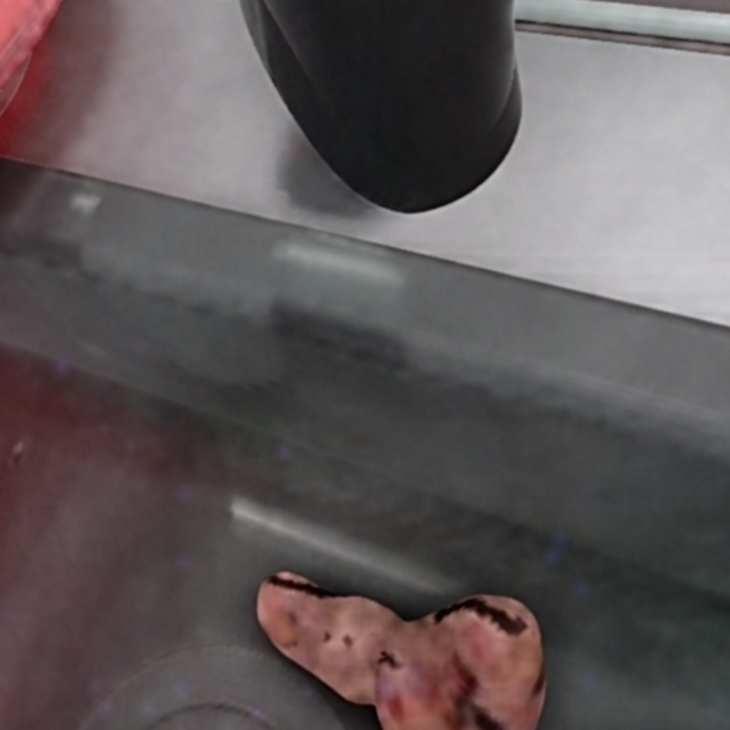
camera-to-spot at (55, 283) distance:
11.6 centimeters.
depth reading for the spot at (42, 439):
16.9 centimeters.
the spot at (56, 178) observed depth:
11.4 centimeters.
distant one of the spot at (27, 406), the spot at (380, 337):
The spot at (27, 406).
